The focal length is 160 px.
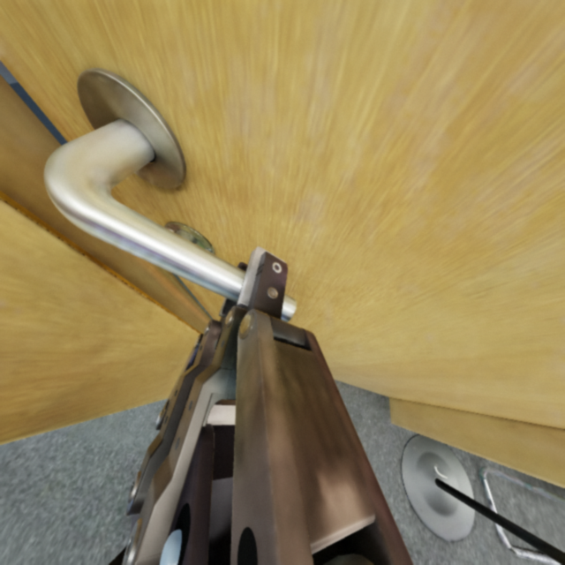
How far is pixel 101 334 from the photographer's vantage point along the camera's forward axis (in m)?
0.146

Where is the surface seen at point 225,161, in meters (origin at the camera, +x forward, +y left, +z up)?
(0.088, 0.030, 0.065)

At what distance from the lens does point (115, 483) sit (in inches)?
26.13

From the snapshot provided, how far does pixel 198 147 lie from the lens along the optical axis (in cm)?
8.6

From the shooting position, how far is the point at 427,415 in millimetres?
714

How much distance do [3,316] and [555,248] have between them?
0.289 meters

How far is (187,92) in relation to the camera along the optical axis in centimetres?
6.8

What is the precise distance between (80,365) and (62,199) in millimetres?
151

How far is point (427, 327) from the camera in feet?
0.571

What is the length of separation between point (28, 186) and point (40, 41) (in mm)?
74

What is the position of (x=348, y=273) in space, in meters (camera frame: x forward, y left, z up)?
(0.136, -0.055, 0.008)

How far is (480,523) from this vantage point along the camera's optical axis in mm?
743

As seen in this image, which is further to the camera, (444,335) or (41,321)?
(444,335)

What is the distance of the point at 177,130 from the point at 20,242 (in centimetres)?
10.6

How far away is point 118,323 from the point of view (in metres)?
0.161

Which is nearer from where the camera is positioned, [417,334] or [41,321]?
[41,321]

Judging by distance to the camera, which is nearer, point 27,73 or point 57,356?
point 27,73
